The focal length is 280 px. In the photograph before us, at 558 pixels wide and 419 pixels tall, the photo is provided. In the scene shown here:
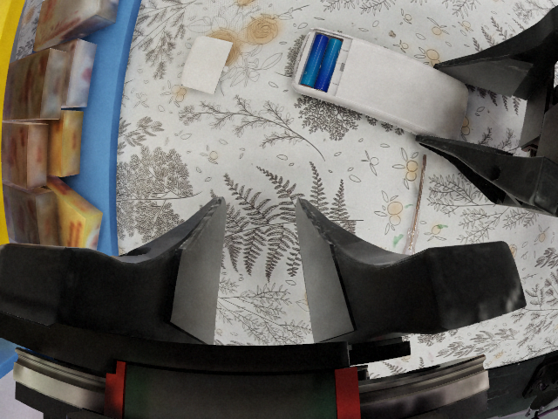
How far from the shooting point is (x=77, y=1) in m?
0.17

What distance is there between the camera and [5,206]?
21.7cm

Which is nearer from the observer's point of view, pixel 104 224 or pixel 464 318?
pixel 464 318

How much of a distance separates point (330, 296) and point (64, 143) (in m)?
0.28

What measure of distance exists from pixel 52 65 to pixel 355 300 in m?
0.30

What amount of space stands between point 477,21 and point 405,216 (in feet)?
0.63

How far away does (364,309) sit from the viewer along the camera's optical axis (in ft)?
0.20

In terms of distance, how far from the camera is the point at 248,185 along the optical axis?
0.743 ft

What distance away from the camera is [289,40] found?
0.636ft

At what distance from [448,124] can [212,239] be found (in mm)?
180

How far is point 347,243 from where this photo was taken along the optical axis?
8.8 cm

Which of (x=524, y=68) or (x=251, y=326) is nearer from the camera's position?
(x=524, y=68)

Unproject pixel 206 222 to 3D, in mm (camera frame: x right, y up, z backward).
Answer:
(-28, -5, -105)

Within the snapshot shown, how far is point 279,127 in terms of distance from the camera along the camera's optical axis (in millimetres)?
212

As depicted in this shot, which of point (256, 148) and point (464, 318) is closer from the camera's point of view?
point (464, 318)

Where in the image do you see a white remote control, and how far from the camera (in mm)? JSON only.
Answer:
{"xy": [397, 90], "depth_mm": 172}

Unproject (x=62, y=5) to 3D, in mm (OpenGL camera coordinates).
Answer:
(-235, 221, -173)

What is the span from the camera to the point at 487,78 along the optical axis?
0.14m
